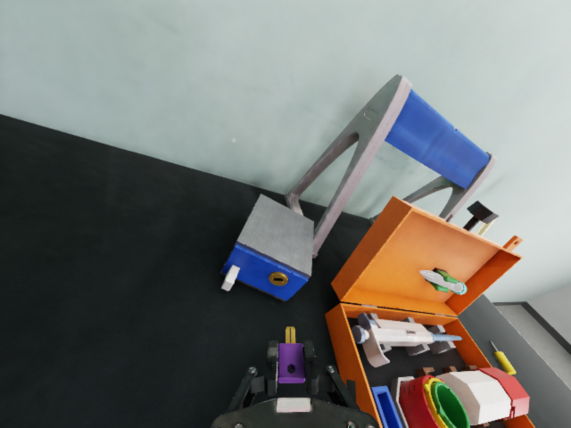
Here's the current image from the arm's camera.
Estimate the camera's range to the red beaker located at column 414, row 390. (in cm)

22.3 cm.

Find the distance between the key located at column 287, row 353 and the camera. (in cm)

17.1 cm.

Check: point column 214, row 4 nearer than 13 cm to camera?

No.

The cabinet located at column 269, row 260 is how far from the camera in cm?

22.1 cm.

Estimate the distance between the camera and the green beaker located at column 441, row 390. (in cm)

22.8 cm.

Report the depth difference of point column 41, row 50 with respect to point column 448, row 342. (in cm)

-7.0 cm.

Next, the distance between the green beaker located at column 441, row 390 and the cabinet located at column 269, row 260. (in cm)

24.4 cm.

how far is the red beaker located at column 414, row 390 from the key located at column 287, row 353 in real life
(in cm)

16.8 cm.

